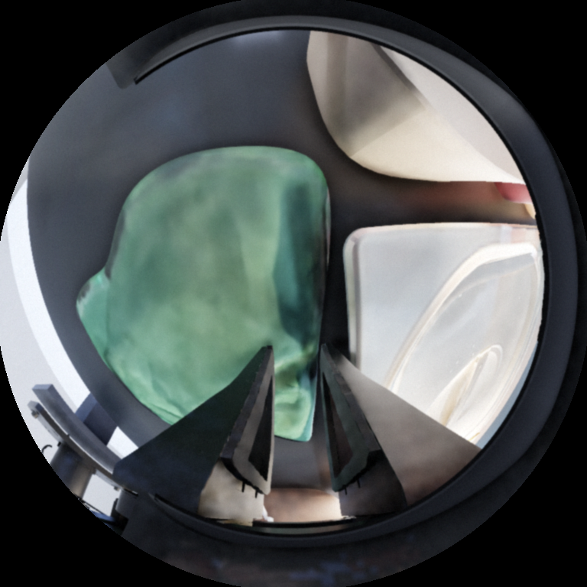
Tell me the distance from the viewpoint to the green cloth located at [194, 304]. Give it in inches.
3.4
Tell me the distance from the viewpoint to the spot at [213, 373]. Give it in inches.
3.8
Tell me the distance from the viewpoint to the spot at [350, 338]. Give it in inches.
3.2
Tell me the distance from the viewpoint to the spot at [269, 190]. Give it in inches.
2.9
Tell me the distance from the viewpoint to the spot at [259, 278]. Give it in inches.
3.3
